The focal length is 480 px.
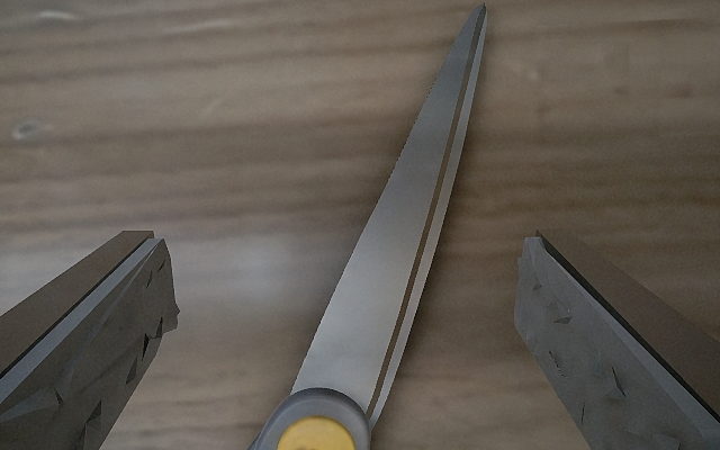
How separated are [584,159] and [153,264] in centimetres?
8.6

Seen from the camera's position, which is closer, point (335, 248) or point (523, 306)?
point (523, 306)

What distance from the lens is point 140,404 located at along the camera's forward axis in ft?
0.354

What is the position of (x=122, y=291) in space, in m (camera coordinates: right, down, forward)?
(-0.028, 0.008, 0.057)

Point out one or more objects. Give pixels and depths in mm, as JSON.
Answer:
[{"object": "grey scissors", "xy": [419, 197], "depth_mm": 96}]

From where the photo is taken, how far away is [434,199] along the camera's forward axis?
0.316 feet

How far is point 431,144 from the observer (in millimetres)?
95

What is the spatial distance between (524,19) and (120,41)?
0.273ft

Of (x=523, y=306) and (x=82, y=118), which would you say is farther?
(x=82, y=118)

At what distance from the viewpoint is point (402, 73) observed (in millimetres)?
101

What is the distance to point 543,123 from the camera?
0.334ft

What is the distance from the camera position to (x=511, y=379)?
0.353 feet

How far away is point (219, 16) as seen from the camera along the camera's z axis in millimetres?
99

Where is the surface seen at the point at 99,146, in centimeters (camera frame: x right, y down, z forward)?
(-5.5, -1.6, 10.2)

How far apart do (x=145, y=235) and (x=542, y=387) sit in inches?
3.48

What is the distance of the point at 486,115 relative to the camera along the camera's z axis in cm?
10.2

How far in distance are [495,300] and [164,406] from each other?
77 millimetres

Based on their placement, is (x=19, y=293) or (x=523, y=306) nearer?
(x=523, y=306)
